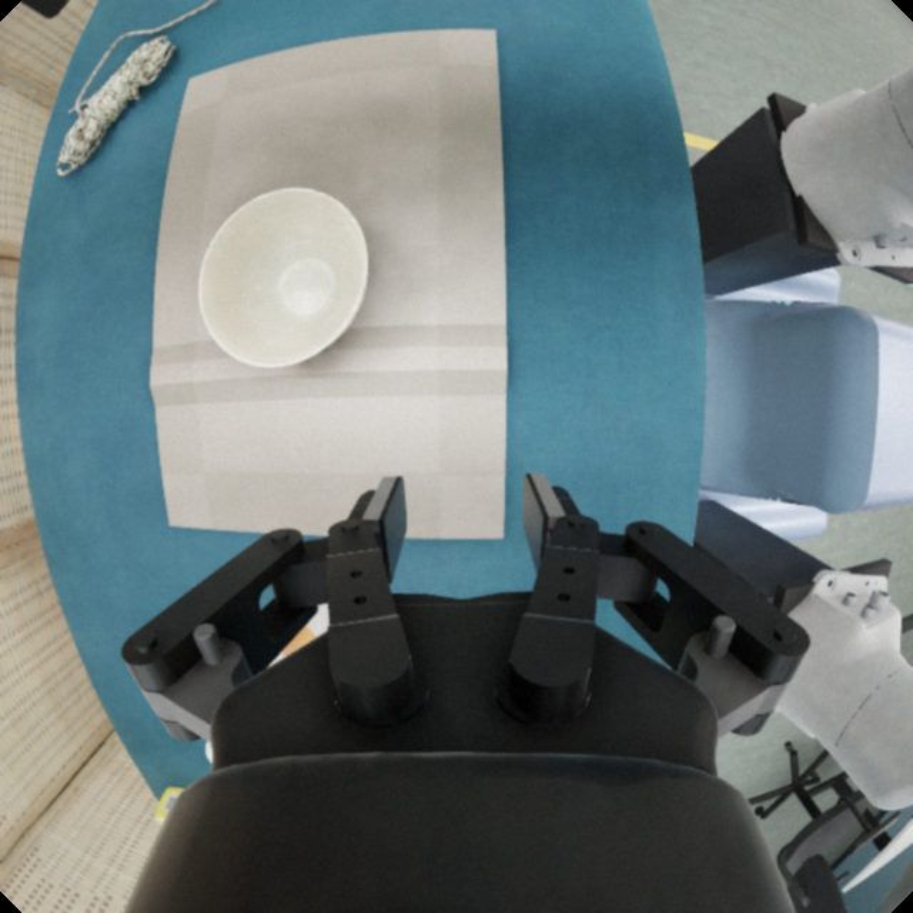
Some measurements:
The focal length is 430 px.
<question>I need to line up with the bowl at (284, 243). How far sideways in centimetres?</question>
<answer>left: 13.2</answer>
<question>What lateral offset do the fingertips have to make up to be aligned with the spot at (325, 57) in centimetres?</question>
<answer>left: 12.1</answer>
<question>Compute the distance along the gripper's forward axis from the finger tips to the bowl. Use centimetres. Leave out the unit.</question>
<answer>17.0</answer>
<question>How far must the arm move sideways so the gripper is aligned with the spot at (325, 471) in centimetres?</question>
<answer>left: 10.5</answer>
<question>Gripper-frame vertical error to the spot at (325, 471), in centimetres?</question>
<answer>down: 4.9</answer>
